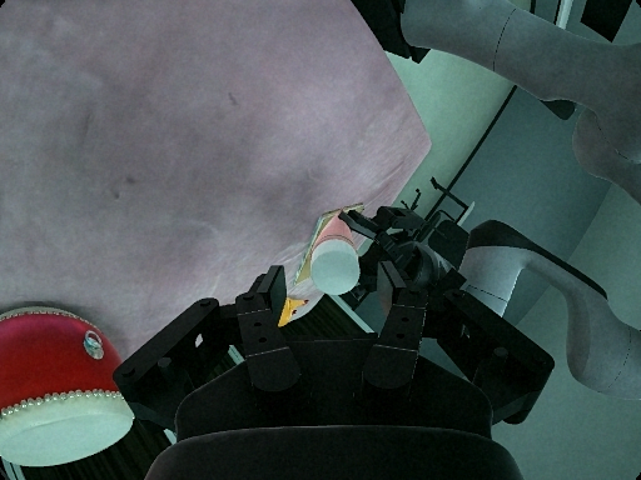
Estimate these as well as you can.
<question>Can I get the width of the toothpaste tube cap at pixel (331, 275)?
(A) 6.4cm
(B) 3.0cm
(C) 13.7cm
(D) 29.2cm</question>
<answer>(B)</answer>
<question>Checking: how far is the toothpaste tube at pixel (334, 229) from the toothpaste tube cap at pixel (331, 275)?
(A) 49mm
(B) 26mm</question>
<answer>(A)</answer>
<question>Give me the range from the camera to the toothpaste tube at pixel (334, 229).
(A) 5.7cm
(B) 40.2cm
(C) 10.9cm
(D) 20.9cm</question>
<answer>(D)</answer>
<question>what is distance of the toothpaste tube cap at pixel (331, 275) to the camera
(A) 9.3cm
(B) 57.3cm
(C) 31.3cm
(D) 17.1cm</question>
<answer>(D)</answer>
